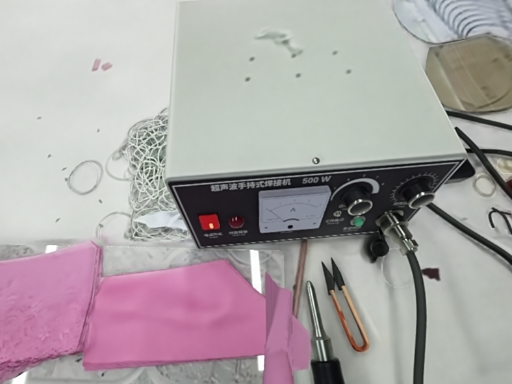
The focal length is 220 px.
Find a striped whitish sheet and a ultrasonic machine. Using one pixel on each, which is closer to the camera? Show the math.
Striped whitish sheet: at (450, 4), depth ≈ 44.0 cm
Ultrasonic machine: at (284, 108), depth ≈ 20.7 cm
Depths: 20.7 < 44.0
Closer: ultrasonic machine
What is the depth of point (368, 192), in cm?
20.6
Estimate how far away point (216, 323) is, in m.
0.240
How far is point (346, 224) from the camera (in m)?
0.252
